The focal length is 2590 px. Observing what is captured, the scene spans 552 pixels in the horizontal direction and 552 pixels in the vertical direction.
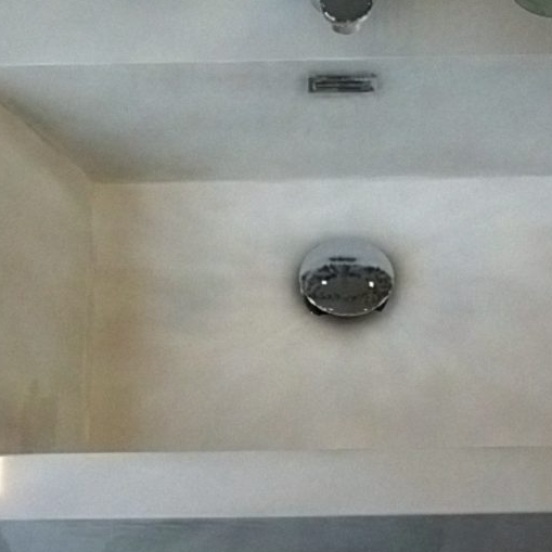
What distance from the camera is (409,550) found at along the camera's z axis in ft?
5.471

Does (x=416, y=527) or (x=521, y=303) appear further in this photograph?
(x=521, y=303)

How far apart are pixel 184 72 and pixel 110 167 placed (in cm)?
11.5

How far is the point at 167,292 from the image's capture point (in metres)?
1.885

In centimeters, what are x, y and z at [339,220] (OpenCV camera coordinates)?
(4.8, -4.1, 192.4)

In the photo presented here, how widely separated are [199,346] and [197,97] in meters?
0.182

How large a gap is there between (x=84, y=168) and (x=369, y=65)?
0.235m

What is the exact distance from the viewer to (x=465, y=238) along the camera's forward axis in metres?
1.913

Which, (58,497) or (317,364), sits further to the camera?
(317,364)

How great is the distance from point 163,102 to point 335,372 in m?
0.235

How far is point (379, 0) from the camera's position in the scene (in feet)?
6.182

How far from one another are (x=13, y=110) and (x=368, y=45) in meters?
0.263

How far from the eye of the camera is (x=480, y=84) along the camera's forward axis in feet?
6.142

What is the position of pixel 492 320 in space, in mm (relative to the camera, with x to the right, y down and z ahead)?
(156, 32, 1867)

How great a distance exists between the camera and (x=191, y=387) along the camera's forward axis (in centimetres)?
183.5

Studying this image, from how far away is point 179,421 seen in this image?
5.961 ft

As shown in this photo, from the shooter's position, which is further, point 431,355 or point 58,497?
point 431,355

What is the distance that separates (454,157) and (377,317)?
14.2 centimetres

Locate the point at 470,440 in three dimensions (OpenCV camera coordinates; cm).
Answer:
(13.5, 11.5, 180.4)

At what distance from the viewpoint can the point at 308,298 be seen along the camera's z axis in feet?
6.128

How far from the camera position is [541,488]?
1640 mm
